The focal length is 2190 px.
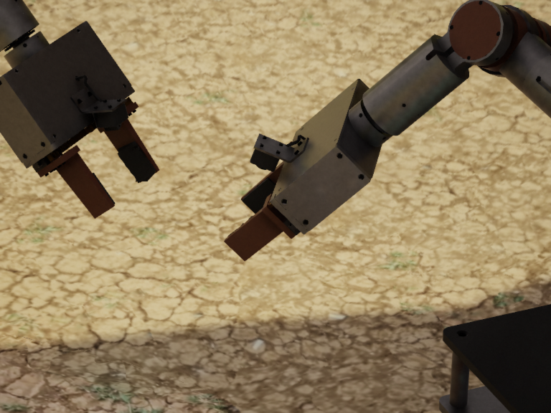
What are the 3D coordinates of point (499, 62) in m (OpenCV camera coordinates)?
(0.192, -0.124, 1.878)

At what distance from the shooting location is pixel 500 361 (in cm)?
235.0

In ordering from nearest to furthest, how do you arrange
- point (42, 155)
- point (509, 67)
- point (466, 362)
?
point (509, 67) → point (42, 155) → point (466, 362)

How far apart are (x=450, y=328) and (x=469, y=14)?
0.615 metres

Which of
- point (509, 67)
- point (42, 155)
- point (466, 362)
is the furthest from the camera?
point (466, 362)

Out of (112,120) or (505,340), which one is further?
(505,340)

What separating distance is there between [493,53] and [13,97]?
444 mm

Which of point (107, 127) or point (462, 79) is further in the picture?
point (107, 127)

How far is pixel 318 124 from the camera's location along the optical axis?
6.483 ft

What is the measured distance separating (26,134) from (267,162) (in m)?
0.227

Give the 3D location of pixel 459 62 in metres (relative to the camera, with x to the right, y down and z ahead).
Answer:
(0.157, -0.124, 1.872)

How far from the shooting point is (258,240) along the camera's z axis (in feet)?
6.407

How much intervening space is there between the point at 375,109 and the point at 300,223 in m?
0.119

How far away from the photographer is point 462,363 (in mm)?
2406

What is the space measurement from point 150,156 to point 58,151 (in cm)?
10.8

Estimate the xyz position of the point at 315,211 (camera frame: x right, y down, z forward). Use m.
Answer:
(0.035, 0.004, 1.899)

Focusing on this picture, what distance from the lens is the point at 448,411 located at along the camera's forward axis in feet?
7.955

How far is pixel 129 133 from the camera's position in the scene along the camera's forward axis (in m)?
2.088

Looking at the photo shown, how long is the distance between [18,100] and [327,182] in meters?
0.307

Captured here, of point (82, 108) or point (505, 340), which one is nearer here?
point (82, 108)

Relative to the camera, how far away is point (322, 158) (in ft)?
6.148

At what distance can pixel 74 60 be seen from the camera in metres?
2.061

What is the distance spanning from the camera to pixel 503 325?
7.920 ft
